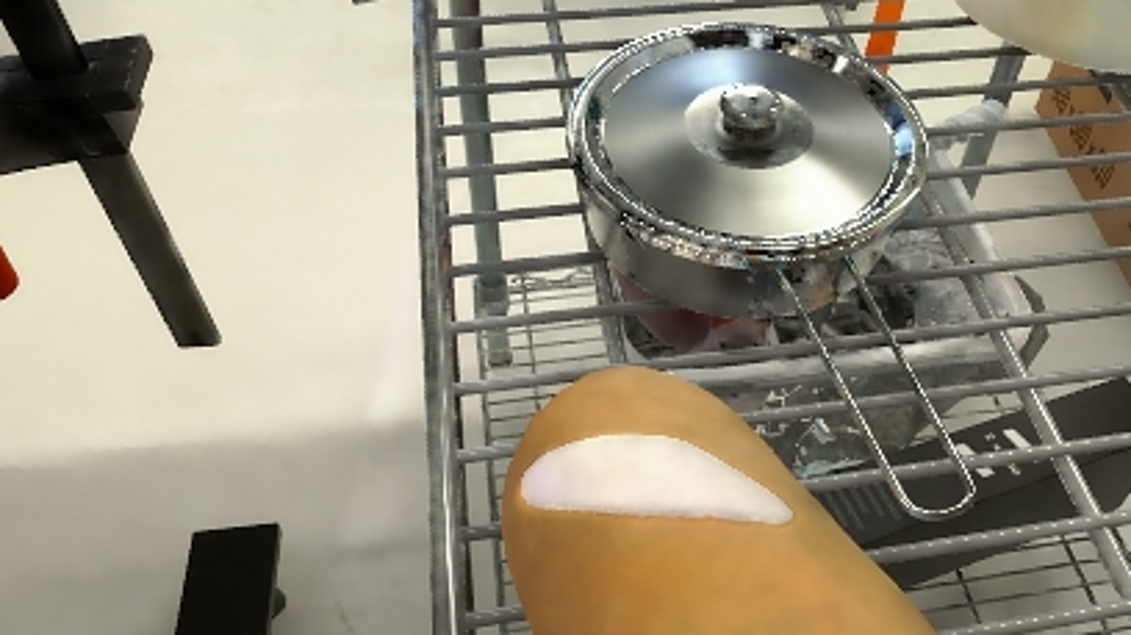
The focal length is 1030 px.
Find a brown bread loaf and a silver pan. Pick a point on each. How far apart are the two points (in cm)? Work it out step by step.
Brown bread loaf: pixel (650, 622), depth ≈ 16.5 cm
Silver pan: pixel (747, 145), depth ≈ 27.5 cm
Offset in the image plane ≈ 9.1 cm
Depth offset = 27.5 - 16.5 = 11.0 cm
Total distance = √(offset in the image plane² + depth offset²) = √(9.1² + 11.0²) = 14.3 cm
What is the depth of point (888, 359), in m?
0.841
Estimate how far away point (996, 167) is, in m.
0.325
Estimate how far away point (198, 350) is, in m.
1.129
